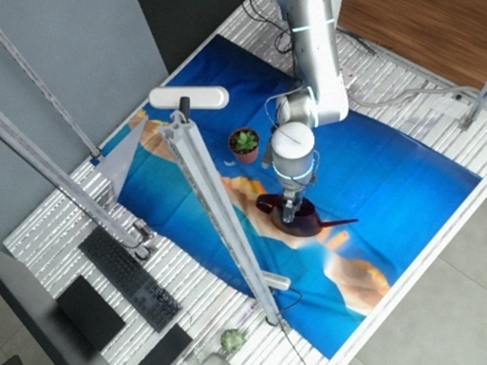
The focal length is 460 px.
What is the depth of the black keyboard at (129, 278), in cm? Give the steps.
True size ≈ 11.7 cm
Edges: (118, 290), (142, 267)
Size in the image = √((142 − 118)² + (290 − 267)²) = 33 px
Depth = focal length × true size ÷ size in the image = 460 × 11.7 ÷ 33 = 163.1 cm
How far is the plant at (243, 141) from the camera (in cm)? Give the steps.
True size ≈ 13.0 cm
Edges: (243, 127), (243, 163)
Size in the image = 163 − 127 = 36 px
Depth = focal length × true size ÷ size in the image = 460 × 13.0 ÷ 36 = 166.1 cm
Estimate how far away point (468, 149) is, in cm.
153.6
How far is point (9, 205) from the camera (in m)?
1.764
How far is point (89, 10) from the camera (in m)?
1.504
